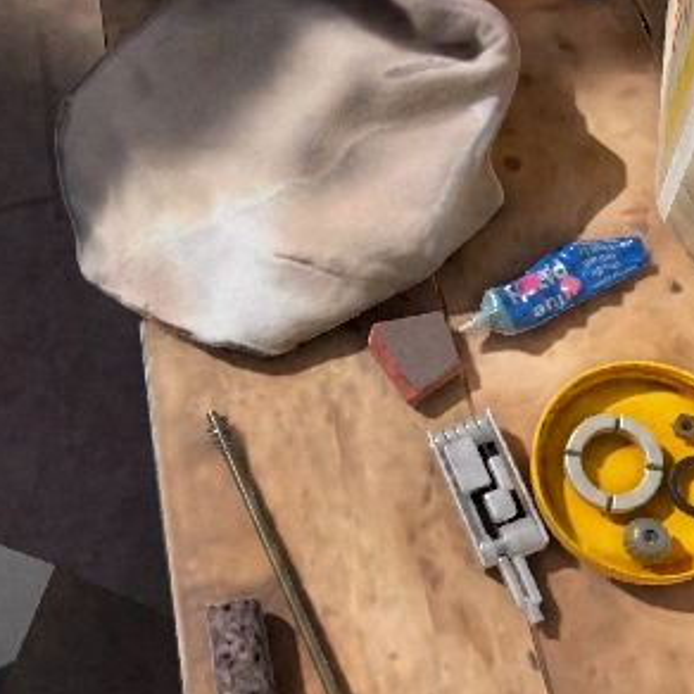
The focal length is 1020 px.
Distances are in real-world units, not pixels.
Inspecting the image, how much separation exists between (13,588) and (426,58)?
0.300 metres

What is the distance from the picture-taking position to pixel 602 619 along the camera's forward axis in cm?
43.1

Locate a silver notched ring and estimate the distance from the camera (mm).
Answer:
[590, 428], 443 mm

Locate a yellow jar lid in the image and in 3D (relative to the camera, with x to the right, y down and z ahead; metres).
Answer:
[592,533], at (0.102, 0.076, 0.440)

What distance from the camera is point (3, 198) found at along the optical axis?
5.333 ft

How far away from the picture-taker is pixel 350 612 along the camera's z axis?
17.27 inches

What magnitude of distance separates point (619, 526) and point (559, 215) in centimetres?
14.8

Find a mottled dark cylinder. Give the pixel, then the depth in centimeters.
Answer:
[229, 642], 41.5 centimeters

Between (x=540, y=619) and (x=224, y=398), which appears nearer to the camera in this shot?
(x=540, y=619)

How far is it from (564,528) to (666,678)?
0.067 meters

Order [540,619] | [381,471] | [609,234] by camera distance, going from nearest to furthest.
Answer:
1. [540,619]
2. [381,471]
3. [609,234]

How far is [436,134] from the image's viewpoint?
0.455m

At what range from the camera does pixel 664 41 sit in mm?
522

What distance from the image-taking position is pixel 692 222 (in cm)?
44.6

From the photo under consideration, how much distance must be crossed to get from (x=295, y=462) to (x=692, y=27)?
25.0 centimetres

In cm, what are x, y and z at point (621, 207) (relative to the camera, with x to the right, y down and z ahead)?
(13.1, -6.8, 49.2)

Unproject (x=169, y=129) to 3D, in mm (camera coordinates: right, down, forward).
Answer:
(-92, -113, 513)

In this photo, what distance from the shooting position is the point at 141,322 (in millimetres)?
511

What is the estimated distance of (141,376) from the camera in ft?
4.938
